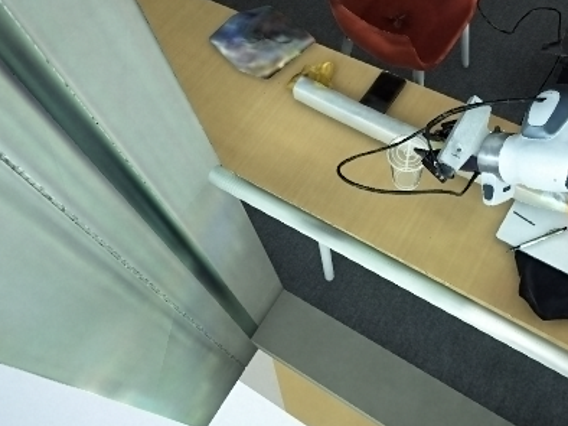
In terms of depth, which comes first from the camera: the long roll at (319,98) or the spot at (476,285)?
The spot at (476,285) is closest.

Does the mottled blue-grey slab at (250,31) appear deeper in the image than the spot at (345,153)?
yes

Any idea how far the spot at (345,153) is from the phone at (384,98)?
My estimate is 0.6 feet.

